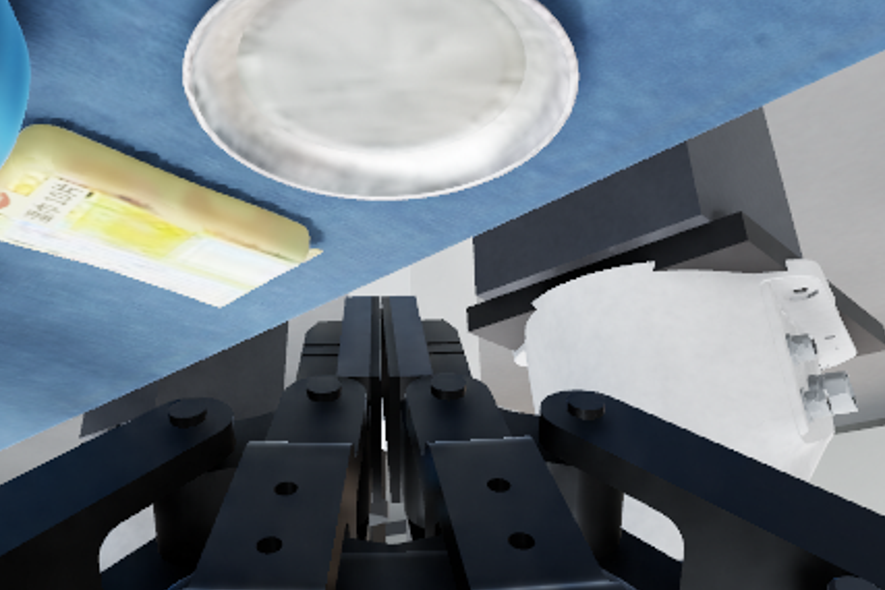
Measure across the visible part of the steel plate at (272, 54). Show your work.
Real size ≈ 13.7 cm
Edges: (182, 75), (578, 75)
Apparent size = 578 − 182 = 396 px
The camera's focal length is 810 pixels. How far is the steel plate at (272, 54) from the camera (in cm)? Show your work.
Depth = focal length × real size ÷ apparent size = 810 × 13.7 ÷ 396 = 28.0 cm
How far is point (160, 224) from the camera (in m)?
0.360
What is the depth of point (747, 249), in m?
0.388
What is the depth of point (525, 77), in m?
0.296
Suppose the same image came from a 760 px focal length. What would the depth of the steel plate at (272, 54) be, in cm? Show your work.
Depth = focal length × real size ÷ apparent size = 760 × 13.7 ÷ 396 = 26.3 cm
